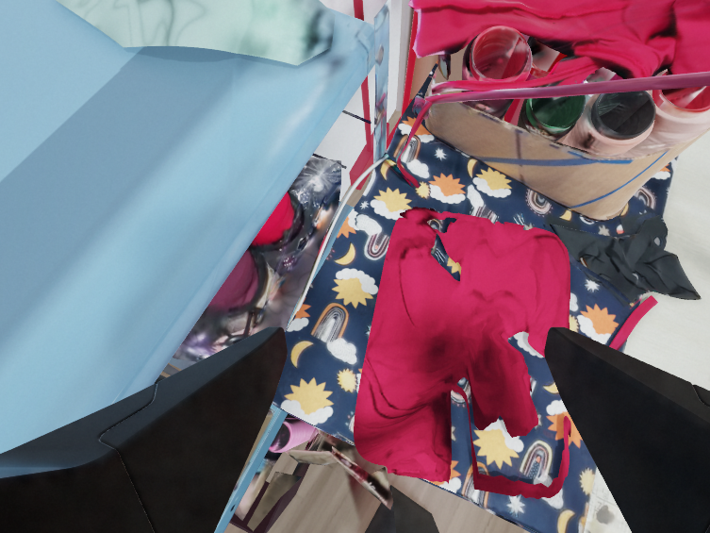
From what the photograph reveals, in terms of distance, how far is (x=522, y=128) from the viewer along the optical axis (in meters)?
0.268

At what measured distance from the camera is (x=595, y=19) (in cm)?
24.5

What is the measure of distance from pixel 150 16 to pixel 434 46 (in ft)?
0.696

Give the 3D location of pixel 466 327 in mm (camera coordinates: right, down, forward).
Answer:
(112, 61, 296)

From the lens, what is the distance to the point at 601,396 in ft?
0.207

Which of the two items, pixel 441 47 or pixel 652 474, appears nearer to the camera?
pixel 652 474

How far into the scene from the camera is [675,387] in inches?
2.00

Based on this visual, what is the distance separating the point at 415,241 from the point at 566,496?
0.269 m

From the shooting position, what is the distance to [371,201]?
360 millimetres

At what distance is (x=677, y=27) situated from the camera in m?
0.210

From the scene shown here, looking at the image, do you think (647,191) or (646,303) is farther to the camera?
(647,191)

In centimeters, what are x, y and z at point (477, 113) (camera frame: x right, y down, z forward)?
(11.7, -14.1, 28.7)

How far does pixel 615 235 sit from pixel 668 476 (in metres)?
0.375

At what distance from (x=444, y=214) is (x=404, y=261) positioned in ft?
0.245

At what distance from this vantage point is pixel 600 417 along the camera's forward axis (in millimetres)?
63

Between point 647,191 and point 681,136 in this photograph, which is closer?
point 681,136

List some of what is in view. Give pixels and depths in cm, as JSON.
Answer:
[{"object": "black fabric scraps", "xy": [618, 261], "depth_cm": 30.1}, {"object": "mint fabric", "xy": [236, 10], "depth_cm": 24.5}, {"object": "red fabric garment", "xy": [398, 391], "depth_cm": 28.1}, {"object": "maroon thread cone", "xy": [492, 53], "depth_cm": 26.8}]

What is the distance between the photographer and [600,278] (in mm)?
307
